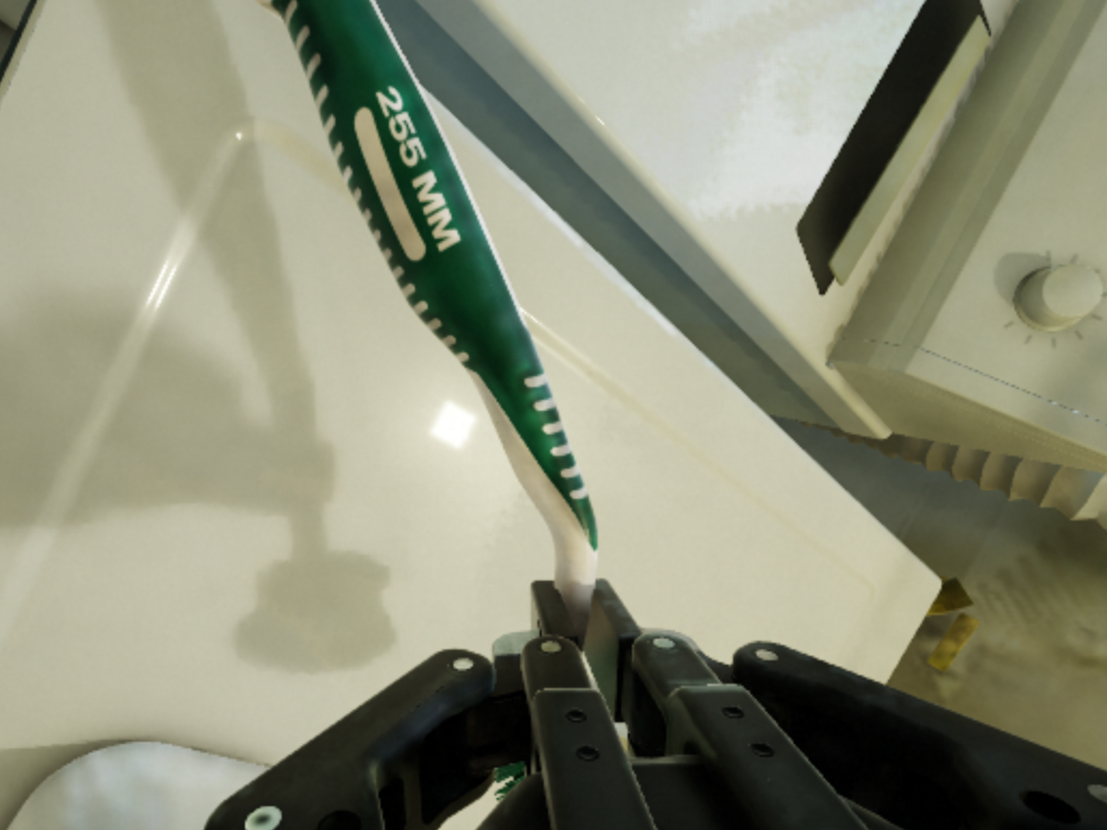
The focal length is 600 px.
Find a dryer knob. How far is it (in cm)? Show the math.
Pixel: (1071, 295)
Endpoints: (1057, 265), (1057, 330)
Apparent size = 330 - 265 = 65 px
Actual size ≈ 4.4 cm
Distance = focal length × actual size / apparent size = 600 × 4.4 / 65 = 40.6 cm
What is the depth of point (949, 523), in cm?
76.4
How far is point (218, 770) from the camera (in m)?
0.213
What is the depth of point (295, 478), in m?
0.207
